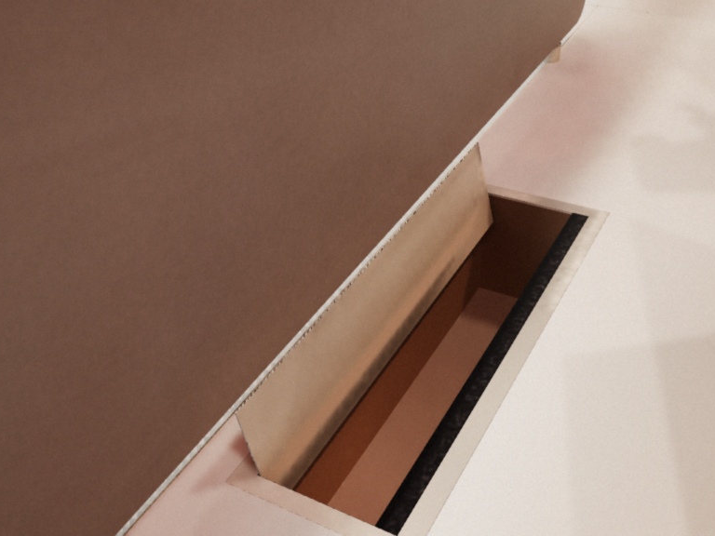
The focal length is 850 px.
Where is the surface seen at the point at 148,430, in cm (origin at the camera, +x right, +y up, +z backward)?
(-11.6, -9.0, -46.9)

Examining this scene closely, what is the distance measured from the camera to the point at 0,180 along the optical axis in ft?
1.101

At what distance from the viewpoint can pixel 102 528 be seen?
455mm

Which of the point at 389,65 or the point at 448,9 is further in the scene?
the point at 448,9

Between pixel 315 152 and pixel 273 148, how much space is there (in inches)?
2.03

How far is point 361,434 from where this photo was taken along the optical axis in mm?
660

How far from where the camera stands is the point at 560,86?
955 millimetres

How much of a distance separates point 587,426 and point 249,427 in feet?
0.703

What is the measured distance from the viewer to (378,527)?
0.487 m

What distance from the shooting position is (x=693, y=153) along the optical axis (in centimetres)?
82.2

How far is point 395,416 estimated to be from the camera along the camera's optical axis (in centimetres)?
70.6

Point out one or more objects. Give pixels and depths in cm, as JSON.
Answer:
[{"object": "cable hatch lid", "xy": [402, 276], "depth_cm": 65.3}]

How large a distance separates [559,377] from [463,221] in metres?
0.200

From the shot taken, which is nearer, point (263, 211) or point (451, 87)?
point (263, 211)

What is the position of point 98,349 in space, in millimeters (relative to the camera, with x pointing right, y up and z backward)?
(-127, -40, -414)

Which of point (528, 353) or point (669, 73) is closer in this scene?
point (528, 353)

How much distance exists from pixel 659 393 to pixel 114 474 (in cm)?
34.9

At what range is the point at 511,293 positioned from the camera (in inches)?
32.57
